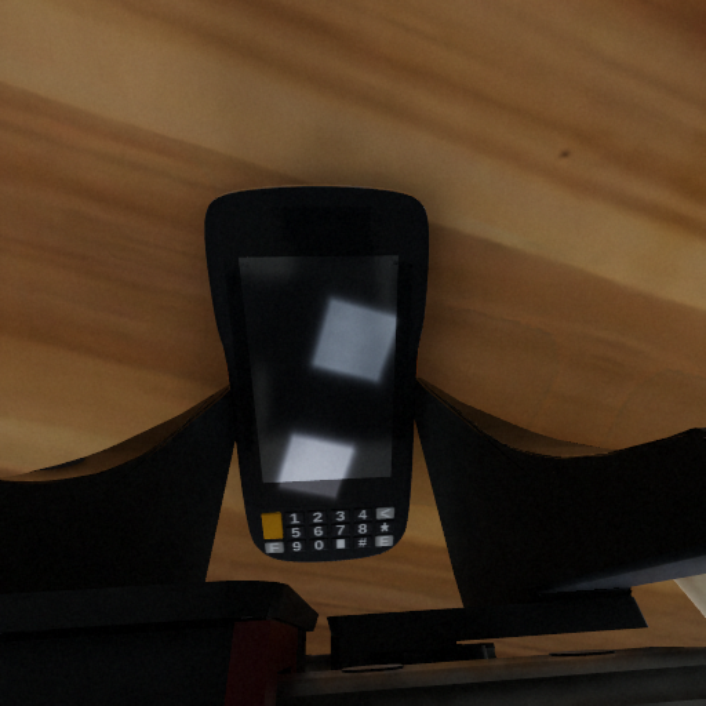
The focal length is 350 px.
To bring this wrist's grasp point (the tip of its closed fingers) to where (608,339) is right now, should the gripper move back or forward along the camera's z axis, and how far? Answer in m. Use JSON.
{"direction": "forward", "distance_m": 0.035}

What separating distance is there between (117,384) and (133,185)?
90 mm

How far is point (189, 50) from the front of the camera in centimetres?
13.2

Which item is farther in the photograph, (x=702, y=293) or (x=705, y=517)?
(x=702, y=293)

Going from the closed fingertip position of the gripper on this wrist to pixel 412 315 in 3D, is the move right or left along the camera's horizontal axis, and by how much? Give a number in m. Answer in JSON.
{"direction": "right", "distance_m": 0.032}

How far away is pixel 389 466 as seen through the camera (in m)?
0.145

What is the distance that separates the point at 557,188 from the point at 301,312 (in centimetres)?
12.7

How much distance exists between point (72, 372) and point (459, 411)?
0.576ft

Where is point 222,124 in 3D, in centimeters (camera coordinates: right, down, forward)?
(-5.2, -9.0, 14.0)

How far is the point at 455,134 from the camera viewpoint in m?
0.147

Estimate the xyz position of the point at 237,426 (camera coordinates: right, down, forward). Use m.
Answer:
(-0.044, 0.028, 0.135)

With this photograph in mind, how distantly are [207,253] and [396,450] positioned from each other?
0.100m

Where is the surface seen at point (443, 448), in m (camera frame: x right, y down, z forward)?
(0.029, 0.031, 0.115)

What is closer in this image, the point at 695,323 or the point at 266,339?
the point at 266,339

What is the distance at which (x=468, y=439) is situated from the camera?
9.5cm

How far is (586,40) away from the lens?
139mm

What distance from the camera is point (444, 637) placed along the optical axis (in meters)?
0.065

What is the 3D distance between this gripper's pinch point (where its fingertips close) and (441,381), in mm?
67

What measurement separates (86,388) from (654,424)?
0.297 metres

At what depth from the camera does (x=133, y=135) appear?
140 millimetres

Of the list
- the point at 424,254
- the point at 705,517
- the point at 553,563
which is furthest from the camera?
the point at 424,254

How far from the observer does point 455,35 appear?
13.6 centimetres

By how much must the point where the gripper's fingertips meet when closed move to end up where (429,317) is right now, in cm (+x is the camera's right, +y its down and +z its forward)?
(4.8, -2.7, 2.6)

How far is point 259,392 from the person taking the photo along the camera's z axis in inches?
5.12

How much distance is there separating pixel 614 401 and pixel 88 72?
0.915 ft

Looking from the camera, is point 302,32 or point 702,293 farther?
point 702,293

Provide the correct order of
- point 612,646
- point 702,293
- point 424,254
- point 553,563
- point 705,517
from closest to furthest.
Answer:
1. point 705,517
2. point 553,563
3. point 424,254
4. point 702,293
5. point 612,646
